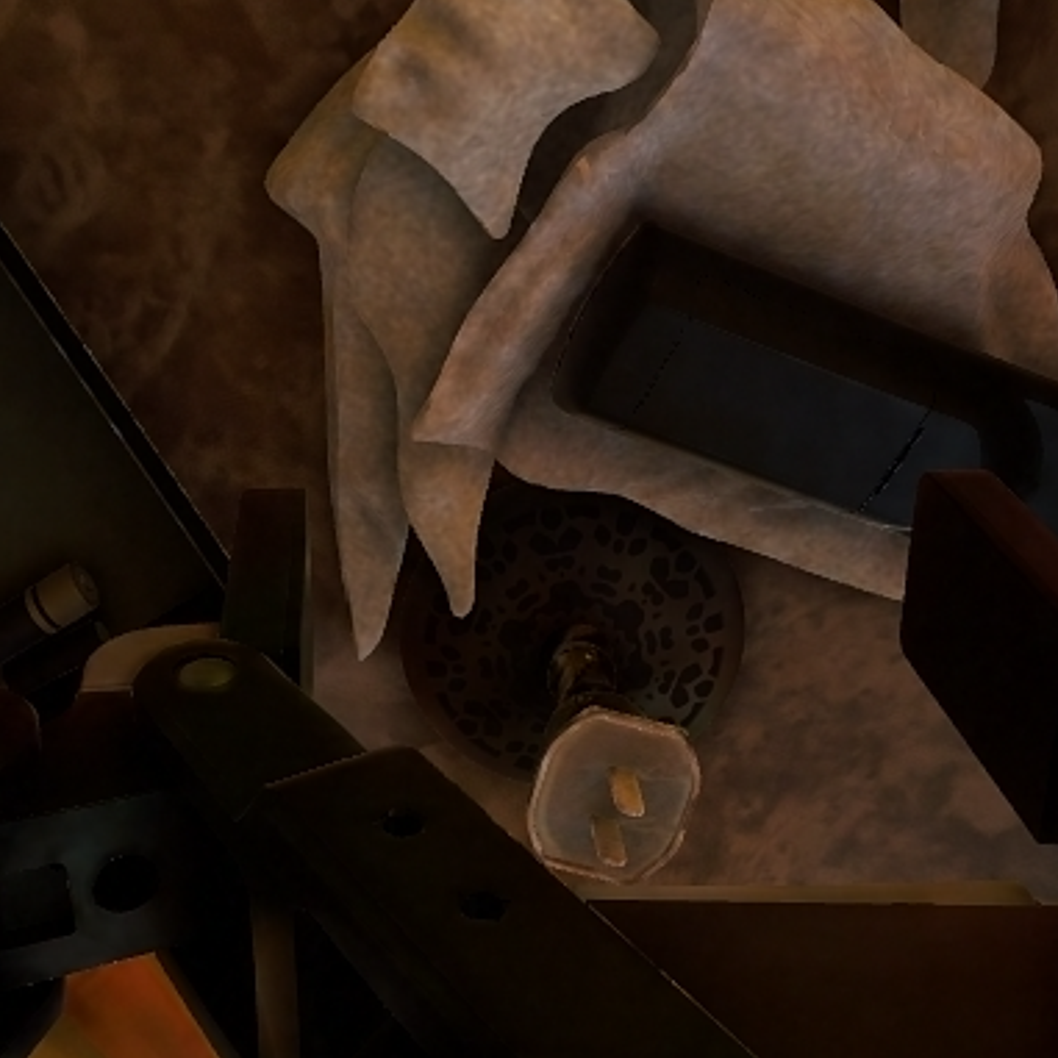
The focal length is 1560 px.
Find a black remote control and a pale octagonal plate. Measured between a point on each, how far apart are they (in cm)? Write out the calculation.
Black remote control: at (1048, 445), depth ≈ 38.0 cm
Pale octagonal plate: at (634, 776), depth ≈ 34.4 cm
Offset in the image plane ≈ 13.0 cm
Depth offset = 38.0 - 34.4 = 3.6 cm
Straight-line distance = √(offset in the image plane² + depth offset²) = √(13.0² + 3.6²) = 13.5 cm
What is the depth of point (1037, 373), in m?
0.394
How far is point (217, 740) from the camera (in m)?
0.111
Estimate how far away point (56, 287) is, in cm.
41.0
